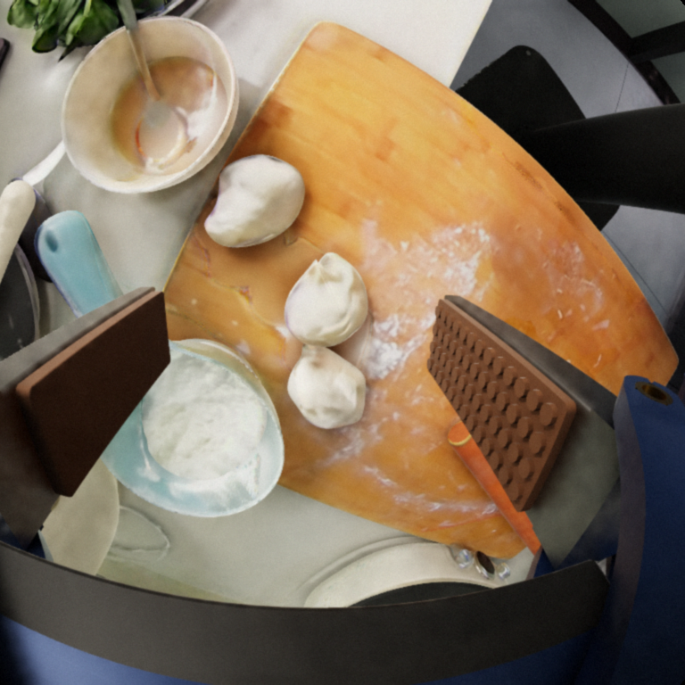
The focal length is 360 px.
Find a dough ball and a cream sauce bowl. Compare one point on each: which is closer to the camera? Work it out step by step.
Dough ball: pixel (335, 380), depth ≈ 27.7 cm
Cream sauce bowl: pixel (169, 152), depth ≈ 24.1 cm
Depths: 24.1 < 27.7
Closer: cream sauce bowl
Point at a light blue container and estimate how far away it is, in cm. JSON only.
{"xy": [193, 500], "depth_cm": 28.2}
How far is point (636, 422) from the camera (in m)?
0.022
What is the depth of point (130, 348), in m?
0.069
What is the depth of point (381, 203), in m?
0.253
